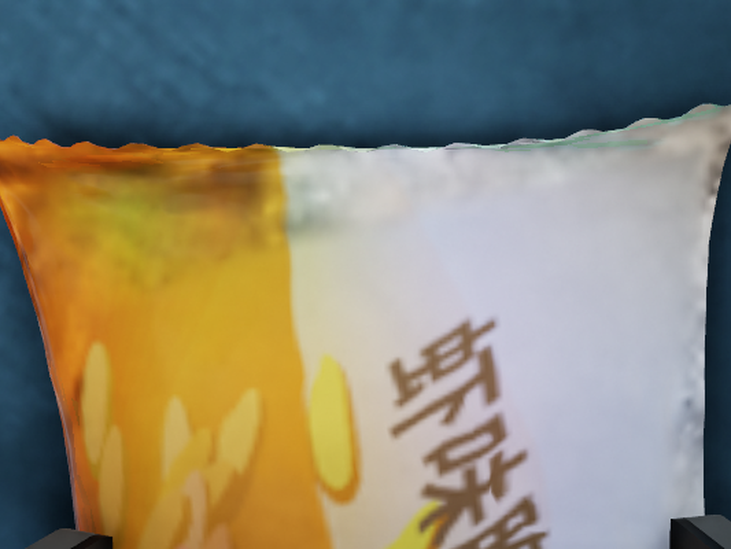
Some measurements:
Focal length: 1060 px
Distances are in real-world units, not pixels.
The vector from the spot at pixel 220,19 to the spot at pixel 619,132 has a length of two inches.
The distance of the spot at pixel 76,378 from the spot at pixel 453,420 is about two inches.
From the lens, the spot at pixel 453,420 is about five inches away.
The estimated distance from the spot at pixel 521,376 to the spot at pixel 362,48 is two inches.
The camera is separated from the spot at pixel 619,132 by five inches.
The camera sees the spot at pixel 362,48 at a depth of five inches.
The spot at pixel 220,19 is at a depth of five inches.
